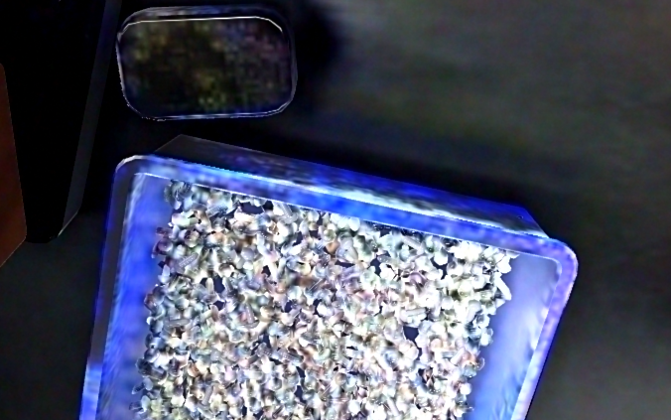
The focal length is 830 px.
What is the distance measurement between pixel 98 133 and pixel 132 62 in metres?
0.029

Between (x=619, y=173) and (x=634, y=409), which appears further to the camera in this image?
(x=634, y=409)

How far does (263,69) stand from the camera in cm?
20.9

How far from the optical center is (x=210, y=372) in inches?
9.66

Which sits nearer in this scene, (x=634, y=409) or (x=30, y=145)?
(x=30, y=145)

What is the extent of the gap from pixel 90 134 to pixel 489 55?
0.107 metres

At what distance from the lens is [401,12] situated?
8.34 inches

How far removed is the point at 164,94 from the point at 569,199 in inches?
4.47

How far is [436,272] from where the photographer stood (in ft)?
0.738

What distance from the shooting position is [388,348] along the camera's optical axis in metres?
0.235

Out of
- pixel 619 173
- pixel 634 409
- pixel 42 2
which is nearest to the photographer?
pixel 42 2

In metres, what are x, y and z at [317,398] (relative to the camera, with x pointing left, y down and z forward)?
(0.005, 0.053, 0.243)

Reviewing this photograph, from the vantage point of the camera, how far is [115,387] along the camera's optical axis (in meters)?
0.231

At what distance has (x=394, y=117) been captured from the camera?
0.224 metres

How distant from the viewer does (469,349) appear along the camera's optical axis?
9.36 inches

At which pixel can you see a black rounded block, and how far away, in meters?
(220, 78), 0.211 meters

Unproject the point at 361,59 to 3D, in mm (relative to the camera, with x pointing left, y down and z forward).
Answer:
(-7, -40, 218)

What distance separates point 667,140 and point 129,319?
152mm
